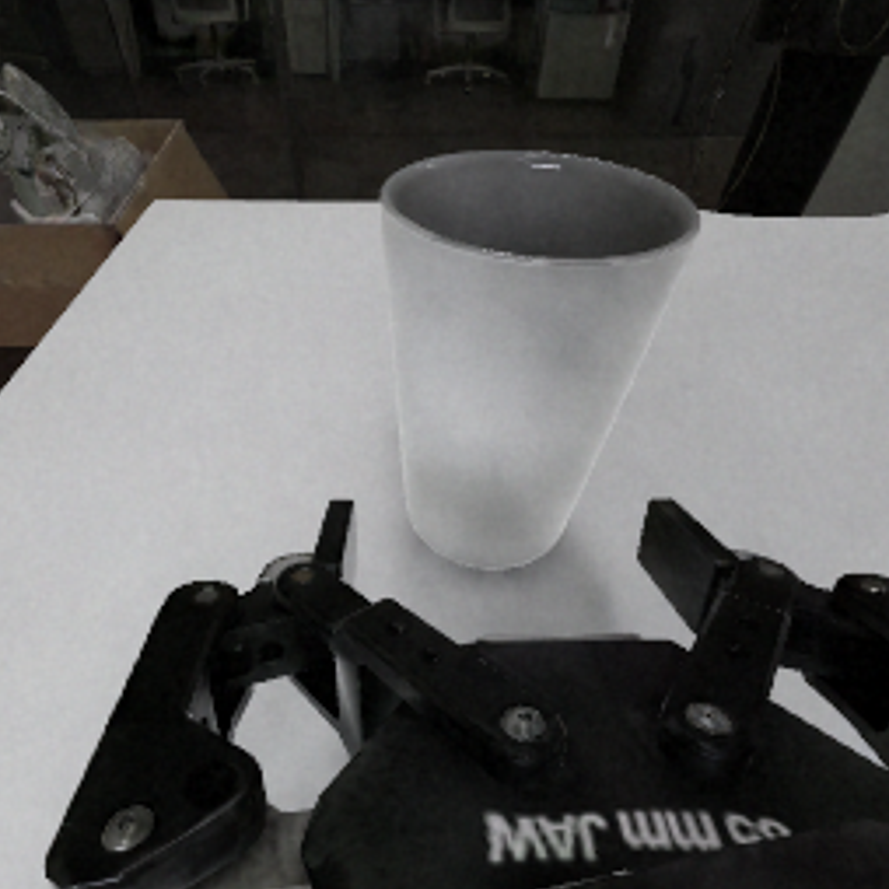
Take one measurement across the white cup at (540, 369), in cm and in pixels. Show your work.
Real size ≈ 13.8 cm
Endpoints: (540, 151), (540, 556)
Size in pixels = 556 - 151 = 405 px
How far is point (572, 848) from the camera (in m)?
0.06
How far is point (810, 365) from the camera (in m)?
0.33
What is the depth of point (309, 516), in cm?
23.3
